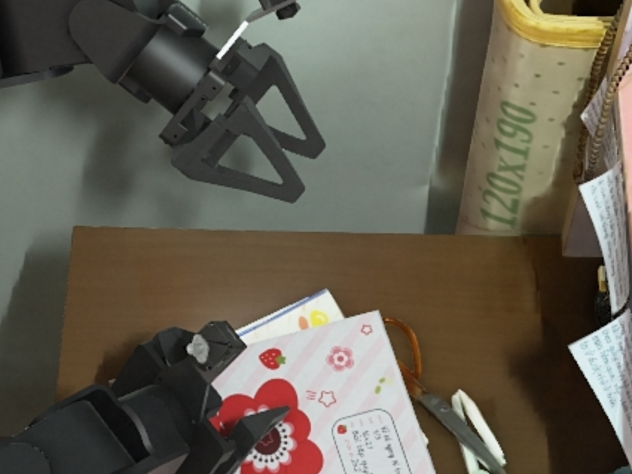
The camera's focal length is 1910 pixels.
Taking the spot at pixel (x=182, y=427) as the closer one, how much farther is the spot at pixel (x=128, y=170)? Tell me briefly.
0.43 m farther.

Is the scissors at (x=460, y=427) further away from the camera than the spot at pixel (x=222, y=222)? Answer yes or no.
No

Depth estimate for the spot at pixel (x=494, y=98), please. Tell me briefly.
Close to 1.47 m.

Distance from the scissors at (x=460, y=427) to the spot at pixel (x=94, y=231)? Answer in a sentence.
That's roughly 0.35 m.

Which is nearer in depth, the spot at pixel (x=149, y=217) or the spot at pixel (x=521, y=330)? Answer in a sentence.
It's the spot at pixel (x=521, y=330).

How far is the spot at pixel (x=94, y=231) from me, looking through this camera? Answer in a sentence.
The camera is 1.58 m from the spot at pixel (x=94, y=231).

